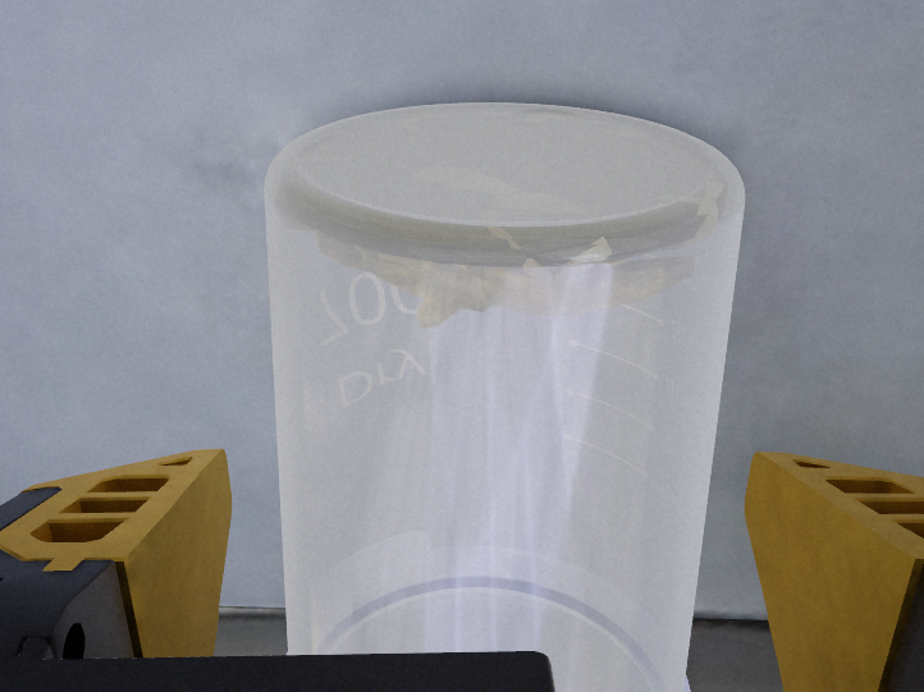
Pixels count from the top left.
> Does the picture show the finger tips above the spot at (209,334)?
no
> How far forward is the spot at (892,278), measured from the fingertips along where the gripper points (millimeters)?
37
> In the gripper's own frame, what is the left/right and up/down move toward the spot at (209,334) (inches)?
2.9 to the left / 0.6 down
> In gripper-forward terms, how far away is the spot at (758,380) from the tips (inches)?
1.8
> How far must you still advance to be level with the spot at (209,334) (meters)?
0.093
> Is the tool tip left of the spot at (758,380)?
yes
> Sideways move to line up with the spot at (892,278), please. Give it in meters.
0.087 to the right
